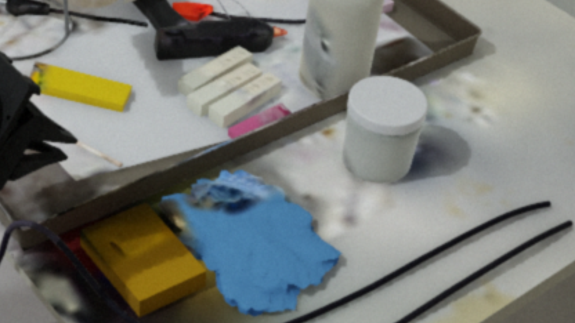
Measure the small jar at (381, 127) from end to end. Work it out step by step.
Real size: about 10.8 cm
Edge pixels: (368, 181), (394, 77)
Size in the image = sqrt((394 - 368)^2 + (181 - 77)^2) = 107 px
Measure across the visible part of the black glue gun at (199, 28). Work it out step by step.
Real size: about 15.3 cm
Edge pixels: (146, 18), (272, 43)
Size in the image = sqrt((272 - 146)^2 + (43 - 18)^2) = 128 px
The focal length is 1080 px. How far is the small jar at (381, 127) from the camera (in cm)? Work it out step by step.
Distance from the camera = focal length * real size / size in the image = 1080 * 10.8 / 107 = 109.0 cm
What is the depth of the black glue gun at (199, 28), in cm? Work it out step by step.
Distance from the camera = focal length * real size / size in the image = 1080 * 15.3 / 128 = 129.1 cm
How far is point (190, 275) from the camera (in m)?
0.974
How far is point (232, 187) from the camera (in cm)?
106.9
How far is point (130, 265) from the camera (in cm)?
98.0
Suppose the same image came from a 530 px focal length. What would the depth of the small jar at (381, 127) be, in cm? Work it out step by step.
Distance from the camera = focal length * real size / size in the image = 530 * 10.8 / 107 = 53.5 cm
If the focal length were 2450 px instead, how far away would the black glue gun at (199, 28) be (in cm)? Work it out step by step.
Distance from the camera = focal length * real size / size in the image = 2450 * 15.3 / 128 = 292.9 cm
